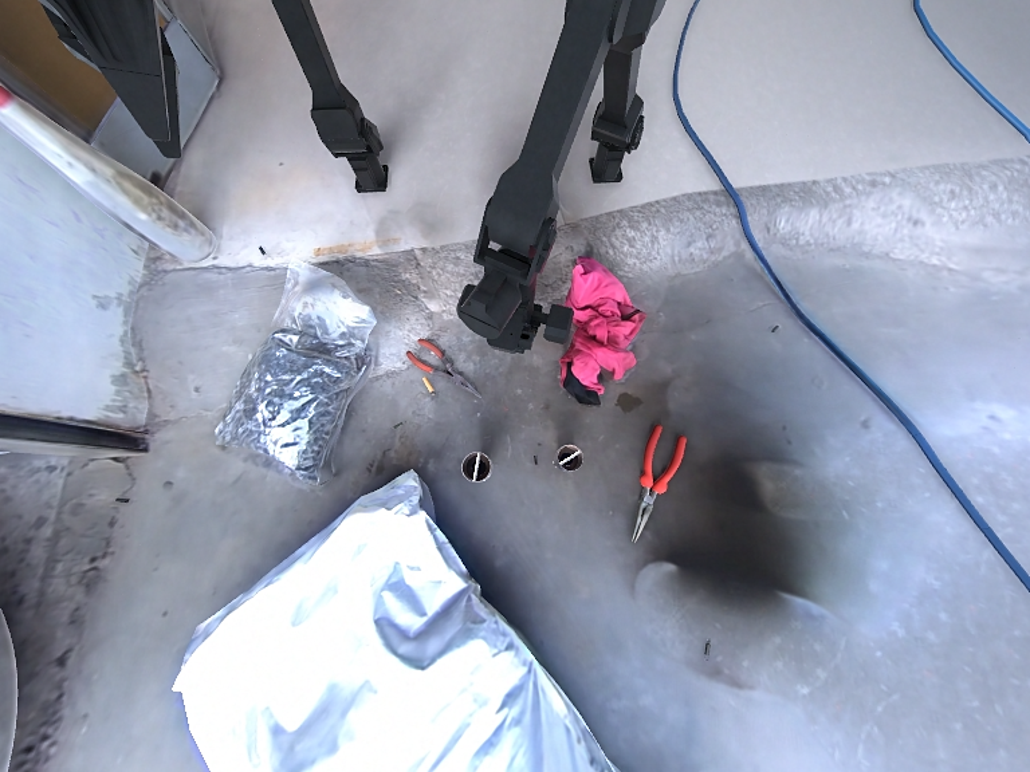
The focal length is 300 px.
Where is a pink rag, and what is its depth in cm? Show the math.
Pixel: (597, 315)
Endpoints: (583, 404), (613, 276)
Span in pixels = √((613 − 583)² + (404 − 276)²) = 131 px
Actual span ≈ 24.2 cm
Depth = focal length × actual span ÷ span in pixels = 300 × 24.2 ÷ 131 = 55.4 cm
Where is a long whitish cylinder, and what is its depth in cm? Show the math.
Pixel: (124, 199)
Endpoints: (87, 198), (113, 159)
Span in pixels = √((113 − 87)² + (198 − 159)²) = 47 px
Actual span ≈ 6.9 cm
Depth = focal length × actual span ÷ span in pixels = 300 × 6.9 ÷ 47 = 44.0 cm
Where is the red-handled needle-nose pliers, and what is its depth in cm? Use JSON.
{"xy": [449, 369], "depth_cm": 56.6}
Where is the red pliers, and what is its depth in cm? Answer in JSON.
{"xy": [659, 488], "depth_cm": 49.9}
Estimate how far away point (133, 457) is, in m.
0.51
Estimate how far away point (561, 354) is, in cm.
58.4
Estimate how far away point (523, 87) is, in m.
0.74
